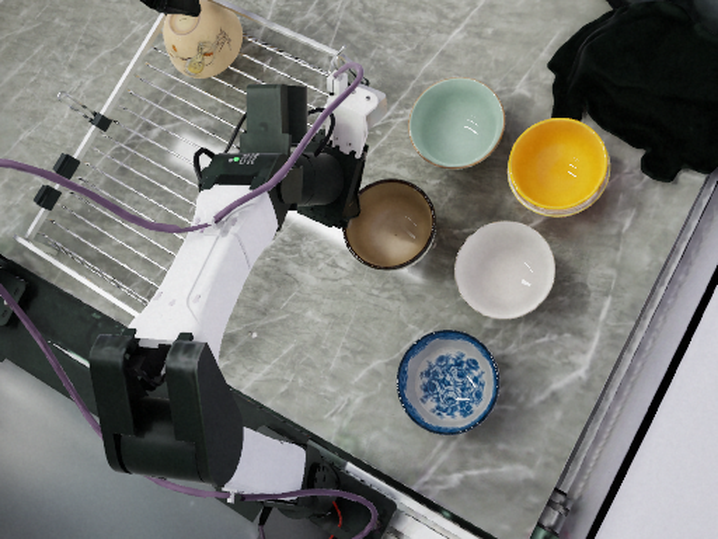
Operator: How far into the scene is pixel column 443, row 72, counting from the camera in centimeters? Leave out the unit.
Robot: 109.0
Operator: How far into the scene is the mint green bowl located at column 455, row 129, counting from the camera in centimeters? Leave out the unit.
Robot: 105.5
Operator: How far into the scene is the yellow bowl located at column 564, row 159, counting from the camera in centimeters? Leave out the unit.
Robot: 99.4
